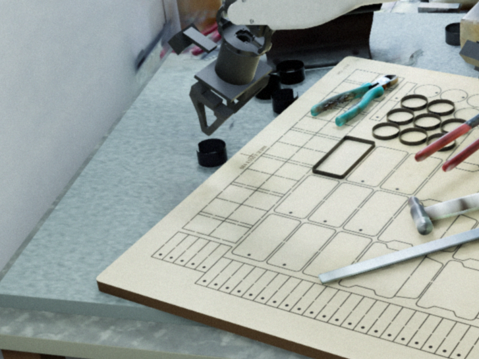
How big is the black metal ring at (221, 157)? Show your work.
Actual size ≈ 4.5 cm
Edges: (197, 155), (226, 150)
Apparent size = √((226 − 197)² + (155 − 150)²) = 29 px
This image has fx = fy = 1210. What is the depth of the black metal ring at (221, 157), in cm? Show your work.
Distance = focal length × actual size / apparent size = 1210 × 4.5 / 29 = 187.8 cm
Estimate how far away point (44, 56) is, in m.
1.78
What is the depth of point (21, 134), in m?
1.73
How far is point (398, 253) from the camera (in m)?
1.54
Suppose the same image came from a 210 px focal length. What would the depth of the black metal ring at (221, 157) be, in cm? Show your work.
Distance = focal length × actual size / apparent size = 210 × 4.5 / 29 = 32.6 cm
